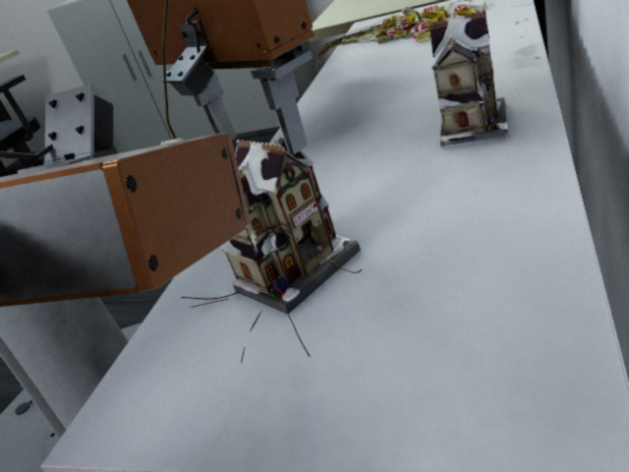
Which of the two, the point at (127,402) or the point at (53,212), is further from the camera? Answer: the point at (127,402)
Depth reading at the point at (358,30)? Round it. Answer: Estimated at 1.29 meters.
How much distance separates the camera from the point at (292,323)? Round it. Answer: I'd estimate 0.48 meters.
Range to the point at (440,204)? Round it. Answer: 0.57 meters or so.
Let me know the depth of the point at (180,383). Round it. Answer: 0.45 meters or so.
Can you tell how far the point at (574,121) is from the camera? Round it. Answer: 1.46 meters, roughly.
